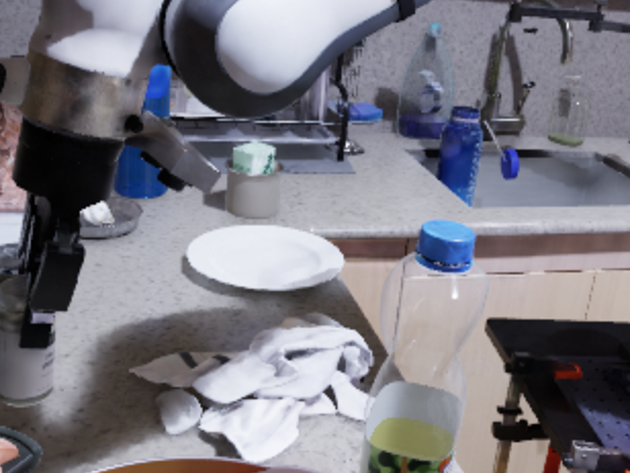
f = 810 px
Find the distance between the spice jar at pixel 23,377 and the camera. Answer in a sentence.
I'd say 66.5 centimeters.
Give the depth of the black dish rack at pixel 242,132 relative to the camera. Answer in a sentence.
The depth is 169.2 centimeters.
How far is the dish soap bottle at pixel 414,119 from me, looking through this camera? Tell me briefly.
189.1 centimeters or so.
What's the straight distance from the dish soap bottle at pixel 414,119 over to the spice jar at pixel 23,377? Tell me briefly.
About 136.8 centimeters, straight-line.
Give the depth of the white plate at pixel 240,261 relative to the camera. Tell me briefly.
Depth: 116.9 centimeters.
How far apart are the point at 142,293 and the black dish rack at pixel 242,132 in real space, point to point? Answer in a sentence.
It's about 69.9 centimeters.
